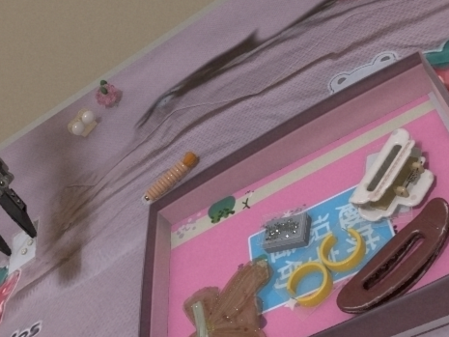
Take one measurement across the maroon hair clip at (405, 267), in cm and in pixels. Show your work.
Real span: about 3.6 cm
Edge pixels: (383, 245), (418, 280)
Span in pixels = sqrt((418 - 383)^2 + (280 - 245)^2) = 49 px
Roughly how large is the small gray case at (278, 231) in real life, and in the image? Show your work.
Real span: about 5.0 cm
Edge pixels: (257, 236), (312, 225)
Span in pixels = sqrt((312 - 257)^2 + (236 - 225)^2) = 56 px
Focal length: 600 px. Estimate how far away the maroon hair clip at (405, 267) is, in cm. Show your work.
Distance = focal length * real span / span in pixels = 600 * 3.6 / 49 = 44.1 cm
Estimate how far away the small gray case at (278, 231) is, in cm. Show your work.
Distance = focal length * real span / span in pixels = 600 * 5.0 / 56 = 53.6 cm
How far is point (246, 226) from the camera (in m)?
0.594
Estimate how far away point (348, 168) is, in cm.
56.2
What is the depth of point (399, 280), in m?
0.433
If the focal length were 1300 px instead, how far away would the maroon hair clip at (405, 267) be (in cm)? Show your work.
Distance = focal length * real span / span in pixels = 1300 * 3.6 / 49 = 95.5 cm
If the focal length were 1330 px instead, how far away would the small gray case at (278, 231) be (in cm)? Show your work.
Distance = focal length * real span / span in pixels = 1330 * 5.0 / 56 = 118.8 cm
